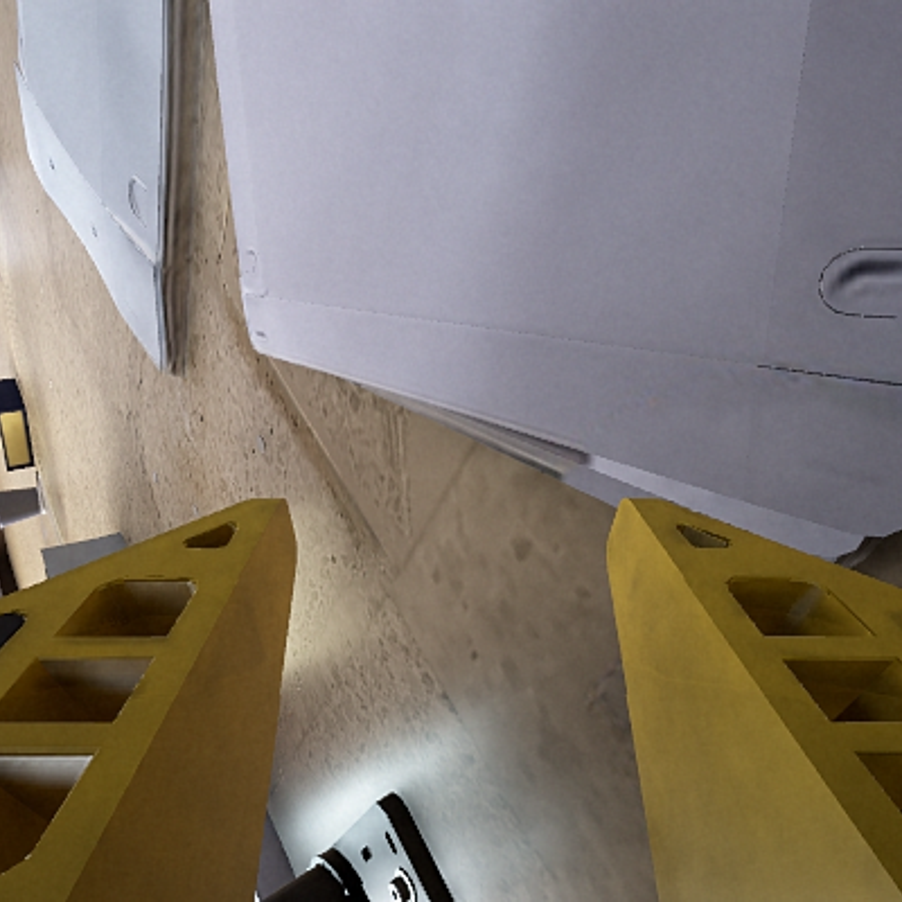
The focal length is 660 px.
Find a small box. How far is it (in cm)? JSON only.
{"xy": [5, 400], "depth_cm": 127.3}
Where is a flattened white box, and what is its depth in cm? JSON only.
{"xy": [80, 43], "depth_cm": 37.4}
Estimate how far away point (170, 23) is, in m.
0.294
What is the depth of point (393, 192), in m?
0.181
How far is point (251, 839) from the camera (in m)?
0.082
